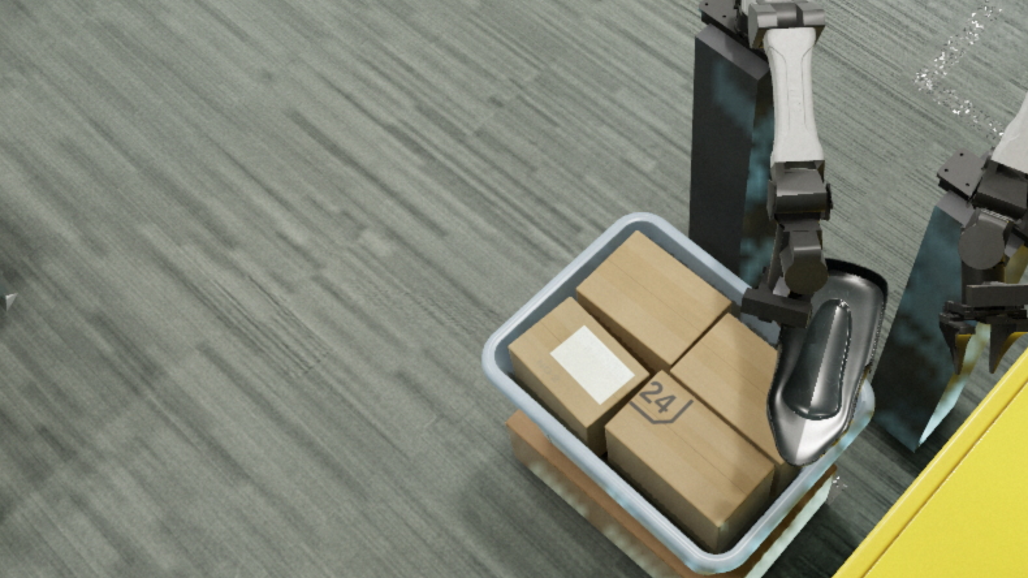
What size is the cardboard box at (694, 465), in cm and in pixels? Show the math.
True span ≈ 29.1 cm
Edges: (626, 404), (752, 517)
Span in pixels = √((752 - 626)² + (517 - 404)²) = 169 px
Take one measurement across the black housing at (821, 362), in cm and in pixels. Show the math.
True span ≈ 32.8 cm
Edges: (796, 467), (847, 261)
Span in pixels = √((847 - 796)² + (467 - 261)²) = 212 px
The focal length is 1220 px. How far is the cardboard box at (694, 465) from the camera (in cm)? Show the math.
Depth = focal length · true span / span in pixels = 1220 · 29.1 / 169 = 210.1 cm
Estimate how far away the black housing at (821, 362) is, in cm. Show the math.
Depth = focal length · true span / span in pixels = 1220 · 32.8 / 212 = 188.8 cm
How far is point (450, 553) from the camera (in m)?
2.464
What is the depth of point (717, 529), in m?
1.953
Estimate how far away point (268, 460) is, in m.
2.568
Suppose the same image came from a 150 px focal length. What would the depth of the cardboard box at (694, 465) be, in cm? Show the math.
Depth = focal length · true span / span in pixels = 150 · 29.1 / 169 = 25.8 cm
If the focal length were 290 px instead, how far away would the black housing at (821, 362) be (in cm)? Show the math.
Depth = focal length · true span / span in pixels = 290 · 32.8 / 212 = 44.9 cm
